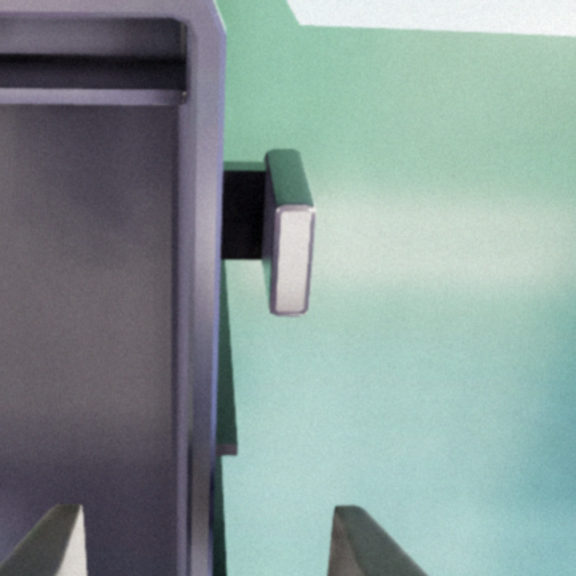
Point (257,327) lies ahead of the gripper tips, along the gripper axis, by 47 mm.
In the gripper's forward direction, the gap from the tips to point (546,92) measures 48 mm.
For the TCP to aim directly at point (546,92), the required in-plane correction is 45 mm right and 37 mm up.
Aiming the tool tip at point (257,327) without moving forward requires 8 mm right and 1 mm up.
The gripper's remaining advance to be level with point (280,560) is 47 mm.
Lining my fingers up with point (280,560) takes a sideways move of 13 mm right.
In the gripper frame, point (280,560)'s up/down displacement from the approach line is 46 mm down.
